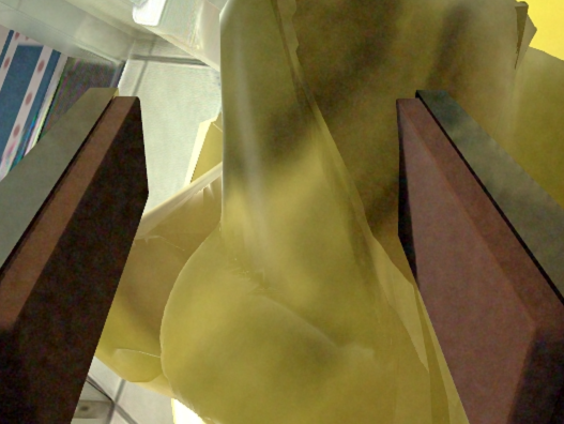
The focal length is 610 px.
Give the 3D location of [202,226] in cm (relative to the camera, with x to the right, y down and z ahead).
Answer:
(-1.2, 0.2, 9.4)

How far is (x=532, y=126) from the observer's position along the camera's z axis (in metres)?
0.115

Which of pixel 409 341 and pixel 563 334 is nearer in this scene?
pixel 563 334

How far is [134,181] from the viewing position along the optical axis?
7.5cm

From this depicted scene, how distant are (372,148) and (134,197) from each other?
1.20 inches

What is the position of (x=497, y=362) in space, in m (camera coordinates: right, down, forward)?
(0.016, 0.011, 0.046)

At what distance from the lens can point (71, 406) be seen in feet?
0.165

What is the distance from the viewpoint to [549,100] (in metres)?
0.119

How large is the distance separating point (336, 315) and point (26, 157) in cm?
3.5

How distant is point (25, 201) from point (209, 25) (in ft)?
2.946

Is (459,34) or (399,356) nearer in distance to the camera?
(399,356)

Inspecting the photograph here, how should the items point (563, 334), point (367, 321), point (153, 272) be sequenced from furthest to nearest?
point (153, 272), point (367, 321), point (563, 334)

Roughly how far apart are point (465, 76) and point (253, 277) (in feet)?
0.168

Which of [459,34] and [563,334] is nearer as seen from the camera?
[563,334]

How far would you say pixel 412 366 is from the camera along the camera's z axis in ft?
0.226

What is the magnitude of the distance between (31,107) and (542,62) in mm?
1576

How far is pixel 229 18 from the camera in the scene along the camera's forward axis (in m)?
0.074

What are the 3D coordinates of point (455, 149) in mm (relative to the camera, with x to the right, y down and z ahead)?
(18, -7, 65)

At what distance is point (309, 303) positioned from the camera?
0.200 ft

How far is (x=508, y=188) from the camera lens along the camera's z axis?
0.183 ft

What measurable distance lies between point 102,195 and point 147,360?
49 mm

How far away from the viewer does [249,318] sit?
5.2 centimetres

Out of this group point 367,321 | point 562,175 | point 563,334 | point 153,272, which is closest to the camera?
point 563,334
